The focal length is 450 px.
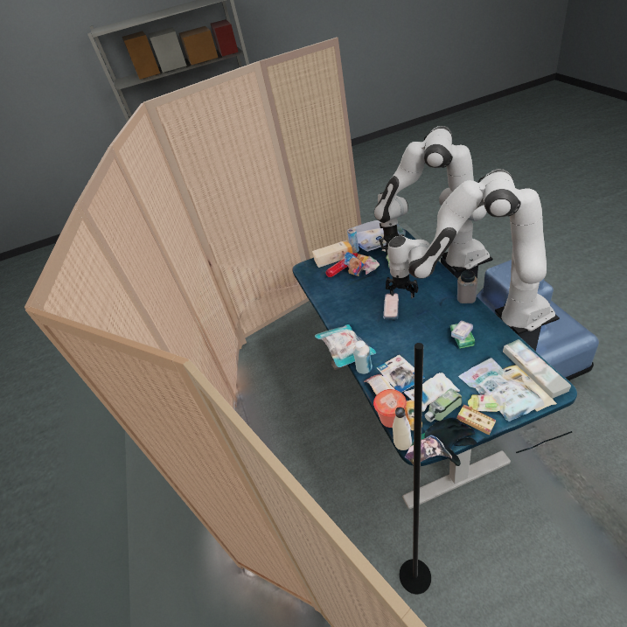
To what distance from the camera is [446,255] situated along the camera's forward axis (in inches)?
95.49

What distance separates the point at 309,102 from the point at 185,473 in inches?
83.09

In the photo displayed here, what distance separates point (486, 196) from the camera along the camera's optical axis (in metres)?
1.59

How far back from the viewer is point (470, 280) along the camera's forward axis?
80.81 inches

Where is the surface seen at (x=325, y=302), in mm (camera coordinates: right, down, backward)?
(64, -59, -2340)

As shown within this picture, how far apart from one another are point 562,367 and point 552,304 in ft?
1.27

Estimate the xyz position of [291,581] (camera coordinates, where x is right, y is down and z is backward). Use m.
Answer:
(-0.088, 1.075, -1.812)

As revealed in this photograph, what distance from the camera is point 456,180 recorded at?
2019 millimetres

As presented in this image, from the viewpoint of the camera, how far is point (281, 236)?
300.2cm

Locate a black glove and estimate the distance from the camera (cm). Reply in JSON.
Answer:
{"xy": [444, 430], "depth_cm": 166.8}

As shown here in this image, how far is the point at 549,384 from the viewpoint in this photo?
1.71 meters

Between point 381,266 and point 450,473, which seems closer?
point 450,473

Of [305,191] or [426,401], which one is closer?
[426,401]

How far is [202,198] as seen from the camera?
8.440 ft

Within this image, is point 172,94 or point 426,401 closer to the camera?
point 426,401

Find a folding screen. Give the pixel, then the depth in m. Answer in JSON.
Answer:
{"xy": [280, 152], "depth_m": 2.691}

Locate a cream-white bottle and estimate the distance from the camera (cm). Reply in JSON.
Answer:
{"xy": [400, 434], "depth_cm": 158.0}

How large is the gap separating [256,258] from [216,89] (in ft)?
3.39

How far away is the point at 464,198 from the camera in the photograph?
163.8 centimetres

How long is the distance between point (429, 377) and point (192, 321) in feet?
4.03
